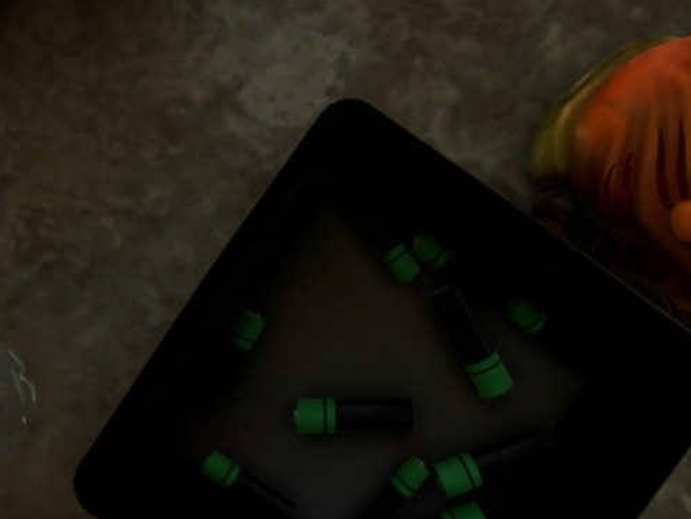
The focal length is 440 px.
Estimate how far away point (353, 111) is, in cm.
14.7
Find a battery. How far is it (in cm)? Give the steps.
Pixel: (386, 414)
Opposite edges: (294, 416), (414, 414)
Size in the image = √((414 − 294)² + (416 − 414)²) = 120 px
Actual size ≈ 5.0 cm
Distance = focal length × actual size ÷ size in the image = 440 × 5.0 ÷ 120 = 18.3 cm
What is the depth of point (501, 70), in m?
0.20
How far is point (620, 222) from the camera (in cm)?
16.5
